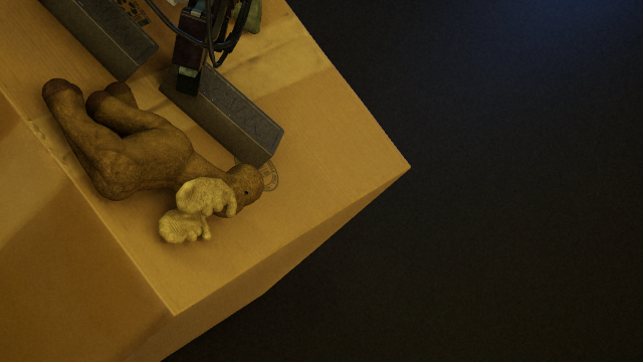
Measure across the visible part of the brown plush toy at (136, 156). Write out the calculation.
Real size ≈ 20.2 cm
Edge pixels: (42, 95), (231, 218)
Size in pixels = √((231 − 42)² + (218 − 95)²) = 225 px
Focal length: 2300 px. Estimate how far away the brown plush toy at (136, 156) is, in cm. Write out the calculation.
Distance = focal length × real size ÷ size in pixels = 2300 × 20.2 ÷ 225 = 206.5 cm
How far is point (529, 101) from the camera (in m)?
3.189
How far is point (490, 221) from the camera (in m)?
2.949
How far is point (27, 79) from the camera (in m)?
2.078
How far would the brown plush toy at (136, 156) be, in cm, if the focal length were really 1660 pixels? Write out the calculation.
Distance = focal length × real size ÷ size in pixels = 1660 × 20.2 ÷ 225 = 149.0 cm
